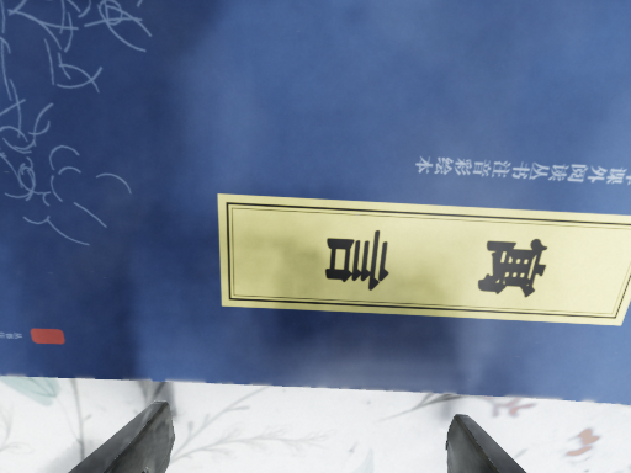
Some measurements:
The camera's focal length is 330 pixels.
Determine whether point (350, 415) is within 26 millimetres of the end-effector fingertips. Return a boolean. true
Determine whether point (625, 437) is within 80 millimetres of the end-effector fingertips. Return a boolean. false
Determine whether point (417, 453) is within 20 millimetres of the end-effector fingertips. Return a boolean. false
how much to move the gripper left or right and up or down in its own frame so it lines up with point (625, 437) right: 98 millimetres and down: 13 millimetres
